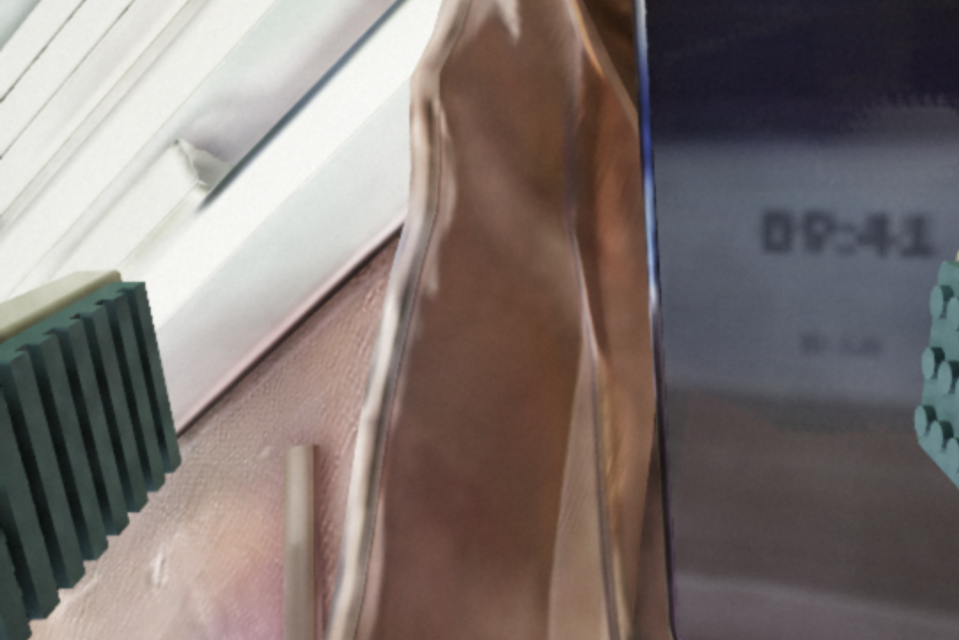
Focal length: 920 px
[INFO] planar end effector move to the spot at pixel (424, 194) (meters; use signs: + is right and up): (-0.02, 0.01)
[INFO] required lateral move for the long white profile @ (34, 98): left
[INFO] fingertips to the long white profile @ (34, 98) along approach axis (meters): 0.22
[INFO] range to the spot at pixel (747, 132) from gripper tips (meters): 0.06
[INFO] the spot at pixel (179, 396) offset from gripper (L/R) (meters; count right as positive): -0.12
